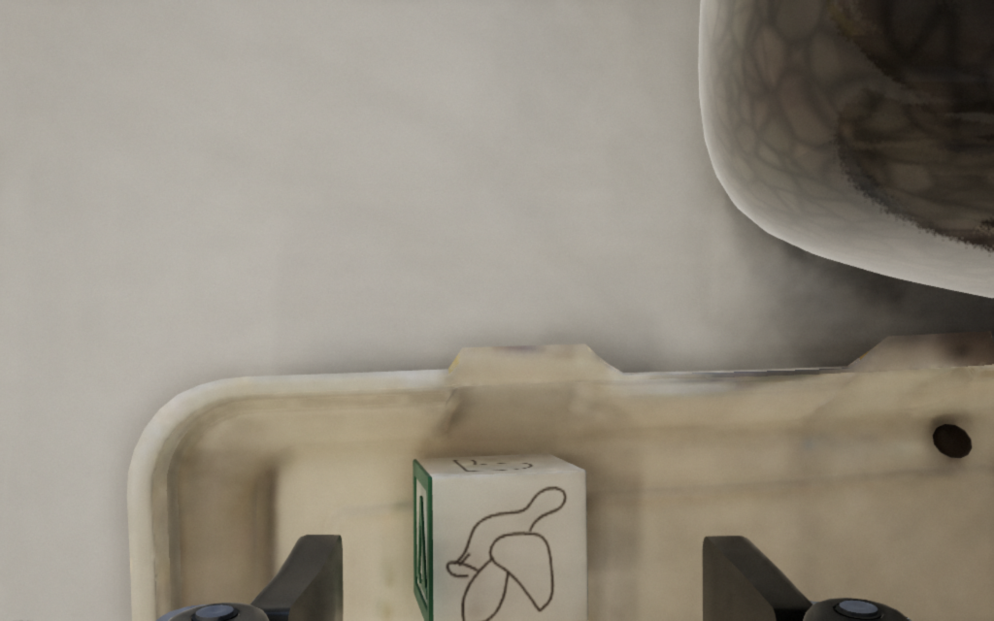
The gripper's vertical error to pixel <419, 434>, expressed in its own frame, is 0.019 metres up.
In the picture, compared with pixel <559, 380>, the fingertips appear lower.
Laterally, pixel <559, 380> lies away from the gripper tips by 0.008 metres right.
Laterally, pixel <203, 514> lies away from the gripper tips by 0.062 metres left.
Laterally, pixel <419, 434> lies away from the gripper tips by 0.021 metres left.
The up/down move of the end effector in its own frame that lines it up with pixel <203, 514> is 0.006 metres up.
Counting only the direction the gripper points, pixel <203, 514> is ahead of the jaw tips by 0.024 metres.
